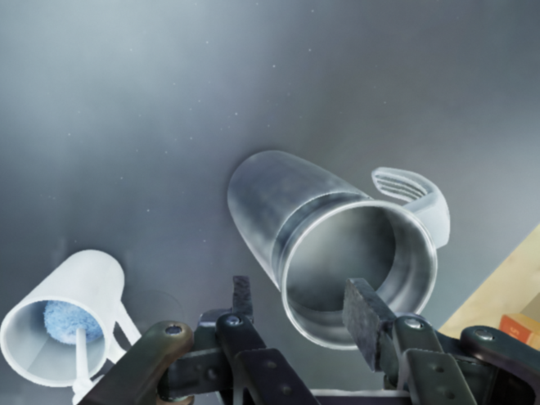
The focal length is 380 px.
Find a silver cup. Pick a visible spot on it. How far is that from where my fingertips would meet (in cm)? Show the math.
Where the fingertips would meet: at (295, 295), depth ~ 17.0 cm
Silver cup: at (315, 228), depth ~ 37.8 cm
Ahead = object depth - fingertip depth = 37.8 - 17.0 = 20.8 cm
Right of the fingertips ~ 5.7 cm
Down from the fingertips ~ -3.3 cm
Straight-line distance = sqrt(ahead**2 + right**2 + down**2) = sqrt(20.8**2 + 5.7**2 + (-3.3)**2) = 21.8 cm
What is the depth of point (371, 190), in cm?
42.8
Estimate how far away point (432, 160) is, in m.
0.424
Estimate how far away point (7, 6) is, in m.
0.345
